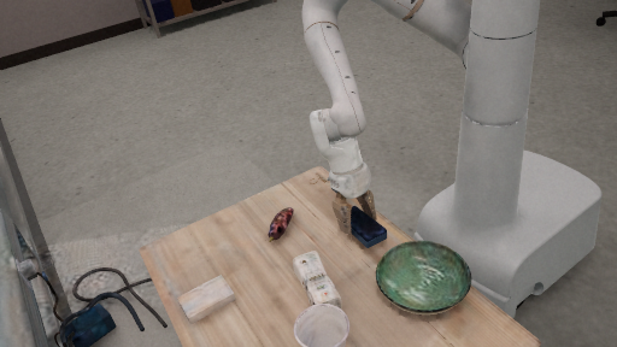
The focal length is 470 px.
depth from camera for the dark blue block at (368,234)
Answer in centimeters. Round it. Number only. 114
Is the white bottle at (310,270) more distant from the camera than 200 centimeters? no
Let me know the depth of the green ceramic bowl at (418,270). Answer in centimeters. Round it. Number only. 110
